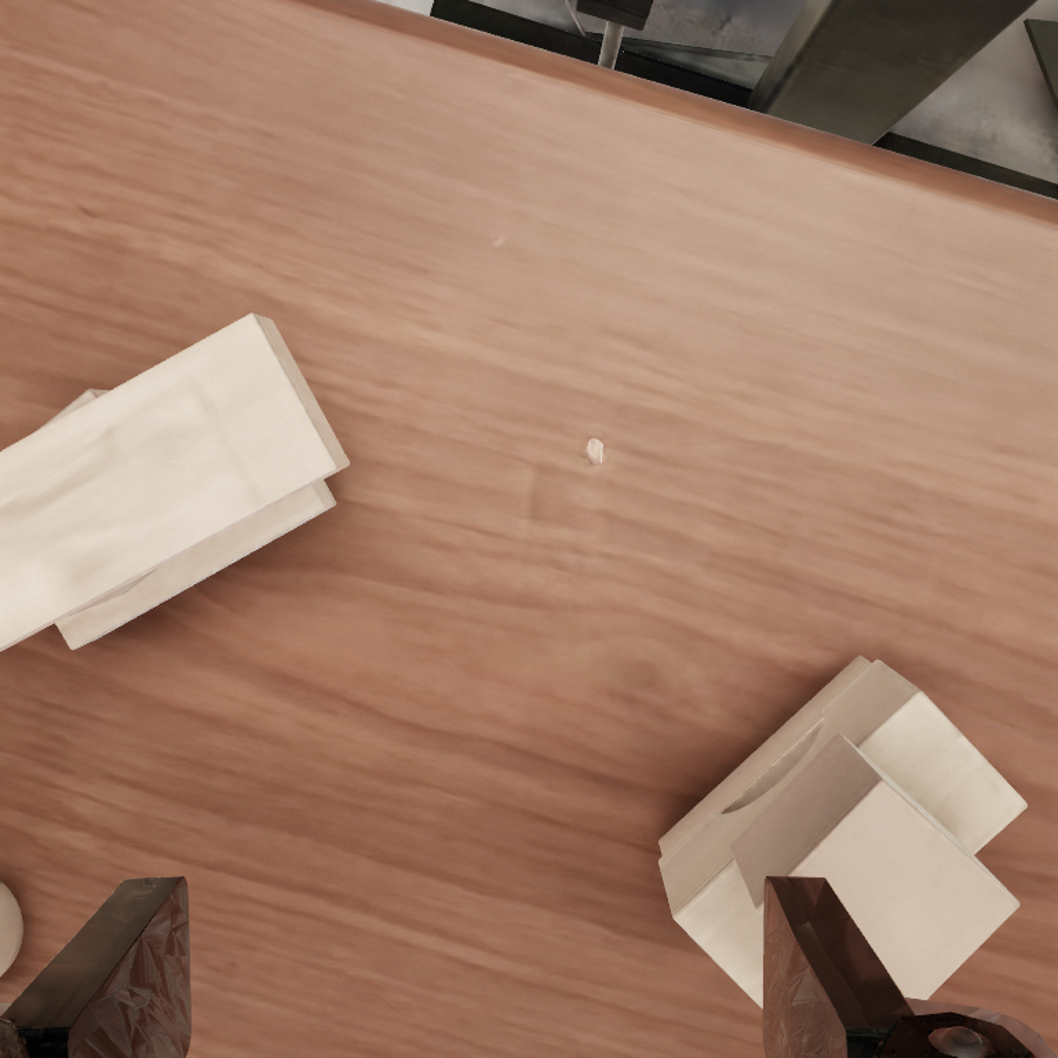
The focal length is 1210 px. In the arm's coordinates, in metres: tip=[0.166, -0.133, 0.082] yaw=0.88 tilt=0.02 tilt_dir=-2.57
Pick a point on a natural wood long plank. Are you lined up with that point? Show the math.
Natural wood long plank: pixel (245, 386)
Where the gripper would land: (506, 712)
Gap right in the picture ≈ -0.041 m
Gap up in the picture ≈ 0.069 m
Picture right, in the arm's axes = (cos(yaw), sin(yaw)) = (cos(0.88), sin(0.88)) = (0.637, 0.771)
Picture up, in the arm's axes = (-sin(yaw), cos(yaw)) = (-0.771, 0.637)
Move = gap right × picture right + gap up × picture up = -0.041 × (0.637, 0.771) + 0.069 × (-0.771, 0.637) = (-0.079, 0.012) m
Goal = tip + move = (0.166, -0.133) + (-0.079, 0.012) = (0.087, -0.121) m
Distance to move = √((-0.079)² + 0.012²) = 0.080 m
Lined up (within 0.02 m)? 0.080 ≥ 0.02, so no
